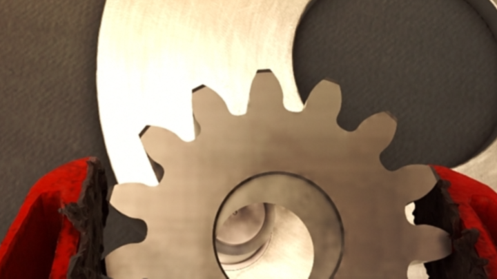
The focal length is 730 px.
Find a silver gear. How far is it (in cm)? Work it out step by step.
Pixel: (317, 175)
Endpoints: (154, 173), (437, 173)
Size in the image = 437 − 154 = 283 px
Real size ≈ 3.6 cm
Distance from the camera = focal length × real size / size in the image = 730 × 3.6 / 283 = 9.3 cm
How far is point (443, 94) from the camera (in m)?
0.17
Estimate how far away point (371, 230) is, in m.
0.09
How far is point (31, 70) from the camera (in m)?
0.17
